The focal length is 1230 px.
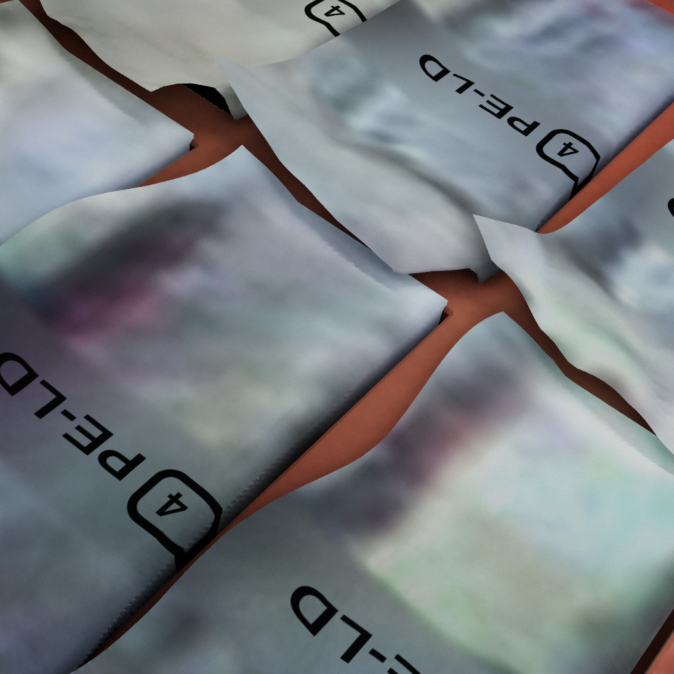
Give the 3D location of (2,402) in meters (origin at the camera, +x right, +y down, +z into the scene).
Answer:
(-0.065, 0.013, 0.239)

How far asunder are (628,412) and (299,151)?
0.09 meters

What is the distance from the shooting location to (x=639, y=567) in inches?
9.29

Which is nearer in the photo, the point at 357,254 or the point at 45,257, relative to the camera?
the point at 45,257

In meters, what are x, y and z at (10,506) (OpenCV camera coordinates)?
(-0.059, 0.031, 0.224)

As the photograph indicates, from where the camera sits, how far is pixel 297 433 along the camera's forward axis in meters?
0.25

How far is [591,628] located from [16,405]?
11.7cm

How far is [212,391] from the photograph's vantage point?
0.25 m

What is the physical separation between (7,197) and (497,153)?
0.12m

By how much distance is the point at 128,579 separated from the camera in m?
0.22

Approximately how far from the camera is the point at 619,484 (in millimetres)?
248

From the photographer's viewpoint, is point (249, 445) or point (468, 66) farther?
point (468, 66)

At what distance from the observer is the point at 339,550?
226 millimetres

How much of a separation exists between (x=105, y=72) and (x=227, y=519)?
13.3cm

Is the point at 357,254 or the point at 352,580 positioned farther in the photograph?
the point at 357,254

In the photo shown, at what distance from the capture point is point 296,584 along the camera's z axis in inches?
8.64

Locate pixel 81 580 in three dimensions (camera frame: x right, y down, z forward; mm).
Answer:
(-45, 43, 217)

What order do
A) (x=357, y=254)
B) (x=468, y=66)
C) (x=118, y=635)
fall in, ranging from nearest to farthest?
(x=118, y=635) < (x=357, y=254) < (x=468, y=66)

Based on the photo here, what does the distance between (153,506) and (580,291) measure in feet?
0.35

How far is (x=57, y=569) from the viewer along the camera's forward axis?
217 mm

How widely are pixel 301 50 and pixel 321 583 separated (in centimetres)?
16.1

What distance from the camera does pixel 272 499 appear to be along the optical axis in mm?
237

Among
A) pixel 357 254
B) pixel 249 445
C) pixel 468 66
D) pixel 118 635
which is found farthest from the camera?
pixel 468 66
